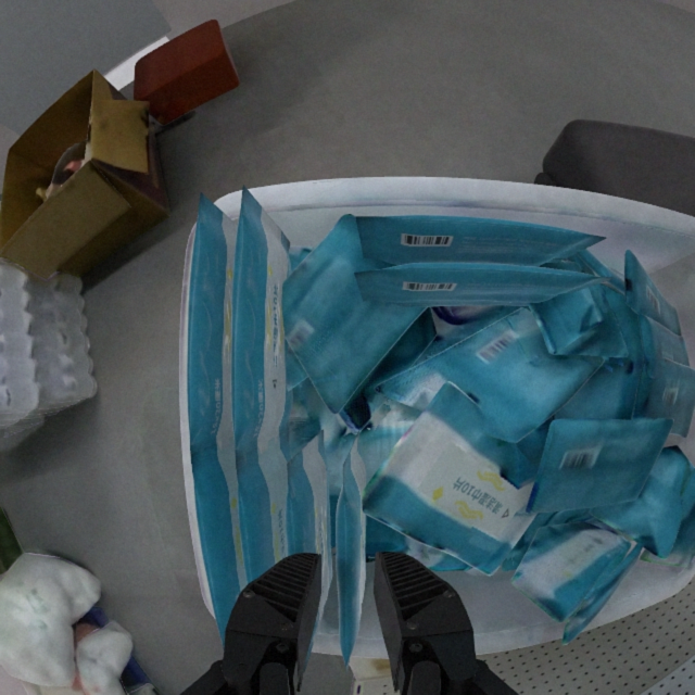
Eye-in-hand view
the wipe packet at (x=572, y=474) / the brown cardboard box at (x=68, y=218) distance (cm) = 93.1
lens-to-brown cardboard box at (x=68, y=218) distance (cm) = 56.3
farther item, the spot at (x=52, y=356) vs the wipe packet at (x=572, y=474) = spot at (x=52, y=356)
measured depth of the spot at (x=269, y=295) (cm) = 18.1
